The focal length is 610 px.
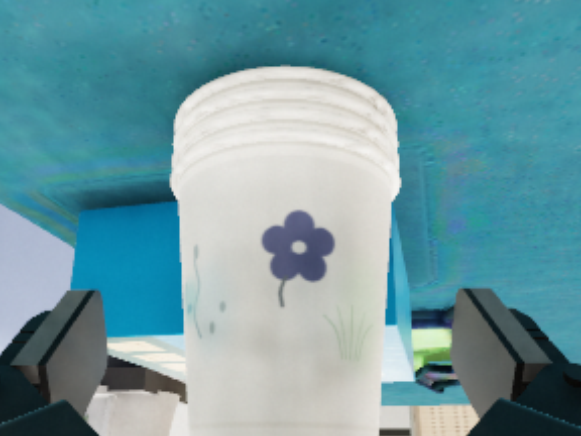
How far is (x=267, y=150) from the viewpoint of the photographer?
0.544 feet

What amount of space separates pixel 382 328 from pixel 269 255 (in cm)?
4.0

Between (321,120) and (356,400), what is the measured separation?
0.248ft

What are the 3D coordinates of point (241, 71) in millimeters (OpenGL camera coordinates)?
(-14, 41, -175)

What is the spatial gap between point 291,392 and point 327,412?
0.41 inches

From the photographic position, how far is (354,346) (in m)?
0.157

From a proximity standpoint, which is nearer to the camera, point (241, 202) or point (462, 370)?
point (462, 370)

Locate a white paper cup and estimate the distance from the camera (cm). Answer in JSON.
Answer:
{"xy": [263, 229], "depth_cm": 16.0}

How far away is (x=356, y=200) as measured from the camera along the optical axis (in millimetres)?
168

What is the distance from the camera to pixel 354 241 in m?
0.165

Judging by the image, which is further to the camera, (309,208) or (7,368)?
(309,208)

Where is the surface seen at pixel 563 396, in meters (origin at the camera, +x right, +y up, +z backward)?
(0.044, -0.029, -0.099)

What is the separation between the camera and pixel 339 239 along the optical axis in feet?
0.532

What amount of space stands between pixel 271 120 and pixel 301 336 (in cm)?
6.0

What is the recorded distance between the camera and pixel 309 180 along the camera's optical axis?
6.44 inches

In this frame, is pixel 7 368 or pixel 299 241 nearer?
pixel 7 368

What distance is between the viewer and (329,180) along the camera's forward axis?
0.543 ft

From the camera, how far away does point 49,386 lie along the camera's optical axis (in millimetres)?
110
